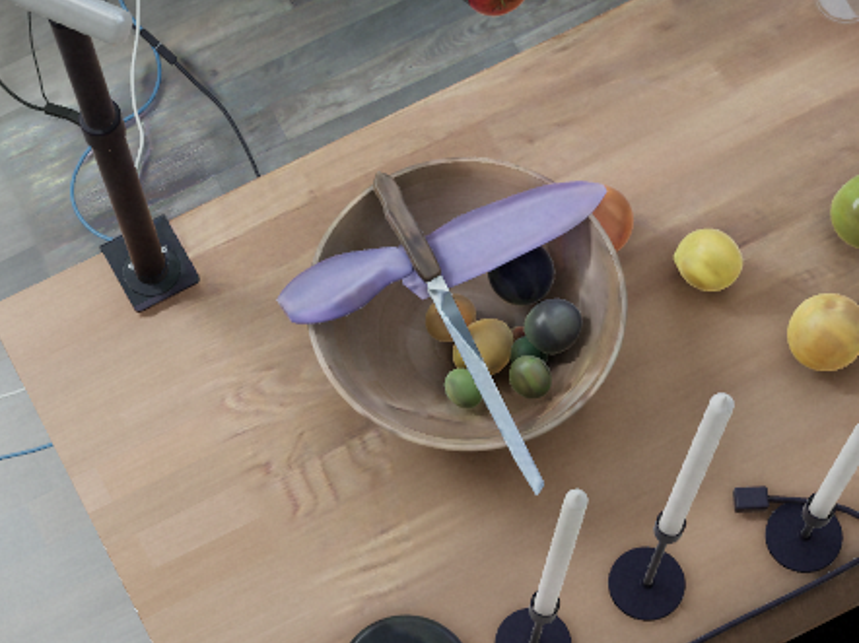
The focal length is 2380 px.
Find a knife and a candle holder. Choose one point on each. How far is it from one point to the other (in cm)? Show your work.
Knife: at (455, 321), depth ≈ 238.7 cm
Candle holder: at (652, 570), depth ≈ 236.5 cm
Offset across the image ≈ 31.5 cm
Depth offset = 238.7 − 236.5 = 2.2 cm
Total distance = √(offset across the image² + depth offset²) = √(31.5² + 2.2²) = 31.6 cm
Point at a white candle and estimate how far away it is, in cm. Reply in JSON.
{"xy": [554, 568], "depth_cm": 212.4}
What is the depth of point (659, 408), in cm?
248.0
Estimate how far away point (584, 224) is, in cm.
243.6
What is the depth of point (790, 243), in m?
2.525
